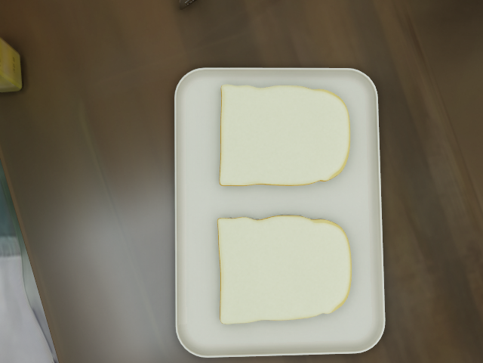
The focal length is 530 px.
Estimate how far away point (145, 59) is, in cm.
58.8
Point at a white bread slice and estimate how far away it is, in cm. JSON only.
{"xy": [319, 139], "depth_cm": 57.5}
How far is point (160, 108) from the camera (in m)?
0.585
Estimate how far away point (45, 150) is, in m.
0.575
